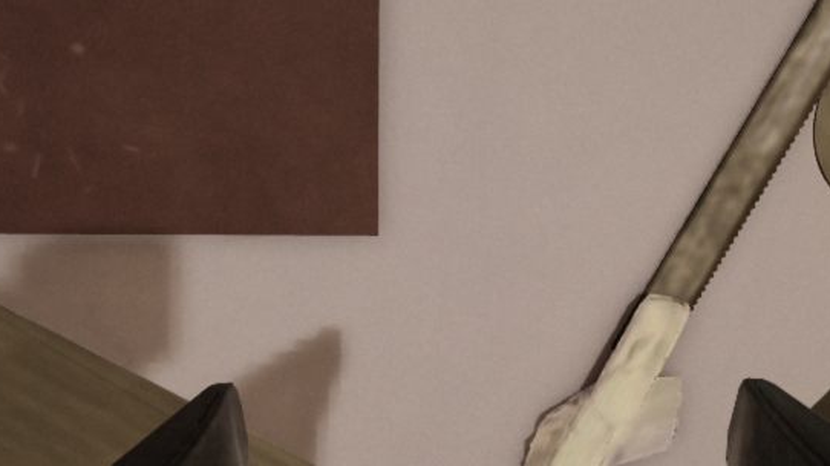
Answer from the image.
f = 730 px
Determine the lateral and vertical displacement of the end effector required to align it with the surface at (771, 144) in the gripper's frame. 107 mm right and 36 mm down.
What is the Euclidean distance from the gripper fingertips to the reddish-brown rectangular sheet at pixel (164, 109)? ~178 mm.
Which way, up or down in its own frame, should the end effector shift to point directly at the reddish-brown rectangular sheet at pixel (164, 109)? Down.
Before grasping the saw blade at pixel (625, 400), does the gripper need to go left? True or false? False.
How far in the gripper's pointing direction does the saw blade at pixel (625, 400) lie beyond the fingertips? ~134 mm.
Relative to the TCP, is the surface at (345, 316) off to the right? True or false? False.
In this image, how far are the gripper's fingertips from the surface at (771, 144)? ~196 mm.
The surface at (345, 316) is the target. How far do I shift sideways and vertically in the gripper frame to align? 45 mm left and 96 mm down.
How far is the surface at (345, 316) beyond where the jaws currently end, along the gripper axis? ~142 mm.
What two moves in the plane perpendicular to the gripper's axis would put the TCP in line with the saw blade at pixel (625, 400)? 60 mm right and 131 mm down.
